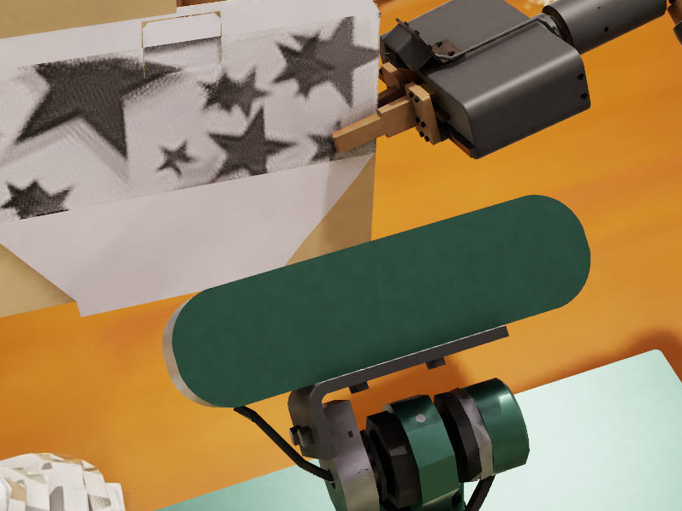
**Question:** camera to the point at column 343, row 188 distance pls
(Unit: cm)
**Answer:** ~108 centimetres.

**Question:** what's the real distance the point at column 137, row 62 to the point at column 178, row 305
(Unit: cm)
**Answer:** ~46 centimetres.

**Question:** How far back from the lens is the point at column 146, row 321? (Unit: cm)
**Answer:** ~138 centimetres.

